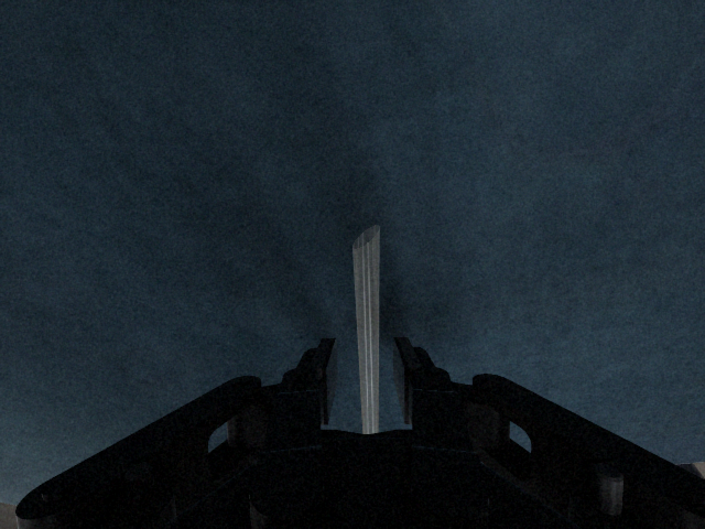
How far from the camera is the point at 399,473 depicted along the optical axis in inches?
2.59

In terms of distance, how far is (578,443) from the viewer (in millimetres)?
72

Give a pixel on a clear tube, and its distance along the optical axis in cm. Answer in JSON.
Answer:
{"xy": [371, 254], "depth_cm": 12.2}

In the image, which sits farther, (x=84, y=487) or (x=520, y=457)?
(x=520, y=457)

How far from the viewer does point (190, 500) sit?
81mm

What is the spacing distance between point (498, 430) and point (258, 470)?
75mm

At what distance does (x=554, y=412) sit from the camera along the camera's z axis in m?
0.084

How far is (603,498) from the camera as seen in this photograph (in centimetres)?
6.3

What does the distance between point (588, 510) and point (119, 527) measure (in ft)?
0.304

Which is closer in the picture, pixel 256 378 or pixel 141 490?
pixel 141 490

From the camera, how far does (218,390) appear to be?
0.328ft

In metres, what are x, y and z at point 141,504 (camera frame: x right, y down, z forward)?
(-0.044, 0.050, 0.066)

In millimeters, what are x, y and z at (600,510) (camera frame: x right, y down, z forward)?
(49, 49, 63)

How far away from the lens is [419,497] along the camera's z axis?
50 mm

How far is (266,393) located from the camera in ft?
0.352

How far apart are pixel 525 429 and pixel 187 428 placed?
0.288ft

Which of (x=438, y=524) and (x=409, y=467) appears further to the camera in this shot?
(x=409, y=467)
